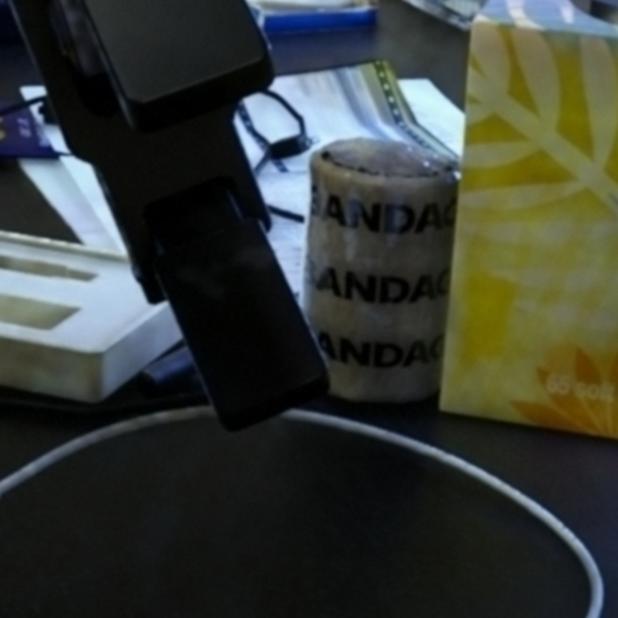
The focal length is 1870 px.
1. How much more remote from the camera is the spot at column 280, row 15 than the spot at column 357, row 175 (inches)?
Around 21.0 inches
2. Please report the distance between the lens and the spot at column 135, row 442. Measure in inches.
Around 22.3 inches
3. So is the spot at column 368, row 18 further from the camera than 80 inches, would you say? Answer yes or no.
No
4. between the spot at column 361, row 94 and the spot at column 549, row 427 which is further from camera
The spot at column 361, row 94
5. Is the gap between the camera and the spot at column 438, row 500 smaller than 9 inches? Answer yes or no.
No
